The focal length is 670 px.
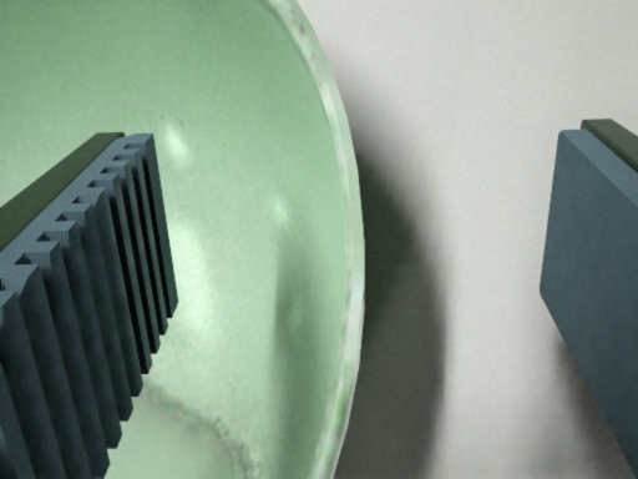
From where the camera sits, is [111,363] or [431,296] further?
[431,296]

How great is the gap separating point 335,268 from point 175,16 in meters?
0.061

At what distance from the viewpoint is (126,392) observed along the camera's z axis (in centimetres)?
7.0

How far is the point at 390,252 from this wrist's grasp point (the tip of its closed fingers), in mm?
62

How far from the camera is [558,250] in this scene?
0.262 feet

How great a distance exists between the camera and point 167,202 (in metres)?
0.157

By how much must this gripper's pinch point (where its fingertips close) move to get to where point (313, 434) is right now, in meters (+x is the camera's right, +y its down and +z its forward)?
(-0.005, 0.035, 0.025)

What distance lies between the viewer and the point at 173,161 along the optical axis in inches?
6.08

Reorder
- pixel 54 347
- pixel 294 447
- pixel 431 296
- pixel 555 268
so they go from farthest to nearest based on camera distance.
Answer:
1. pixel 431 296
2. pixel 294 447
3. pixel 555 268
4. pixel 54 347

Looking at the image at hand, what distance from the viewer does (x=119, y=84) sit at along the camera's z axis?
152 mm

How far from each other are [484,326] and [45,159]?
113 mm

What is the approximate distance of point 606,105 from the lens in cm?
13.8

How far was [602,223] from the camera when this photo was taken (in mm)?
66

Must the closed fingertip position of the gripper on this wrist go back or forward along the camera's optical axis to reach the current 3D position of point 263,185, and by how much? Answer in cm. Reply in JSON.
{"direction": "forward", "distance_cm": 5.2}

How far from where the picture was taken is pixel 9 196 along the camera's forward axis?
0.169 m

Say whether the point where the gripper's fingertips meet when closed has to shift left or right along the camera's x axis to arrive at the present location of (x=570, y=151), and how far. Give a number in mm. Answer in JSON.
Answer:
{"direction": "right", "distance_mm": 24}

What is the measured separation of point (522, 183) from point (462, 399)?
46 mm

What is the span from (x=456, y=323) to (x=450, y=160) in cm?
3.6

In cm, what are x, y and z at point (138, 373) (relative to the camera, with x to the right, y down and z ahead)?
(-2.0, 1.5, 7.4)

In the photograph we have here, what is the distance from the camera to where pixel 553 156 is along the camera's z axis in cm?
13.9

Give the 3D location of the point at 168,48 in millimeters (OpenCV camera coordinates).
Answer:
(-31, -40, 138)

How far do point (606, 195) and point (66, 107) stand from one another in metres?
0.132

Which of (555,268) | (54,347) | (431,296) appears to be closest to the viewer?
(54,347)

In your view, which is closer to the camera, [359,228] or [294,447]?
[359,228]

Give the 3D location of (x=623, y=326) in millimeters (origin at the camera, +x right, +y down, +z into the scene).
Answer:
(28, 8, 61)

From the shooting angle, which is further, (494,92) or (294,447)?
(494,92)

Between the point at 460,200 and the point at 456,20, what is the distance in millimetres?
43
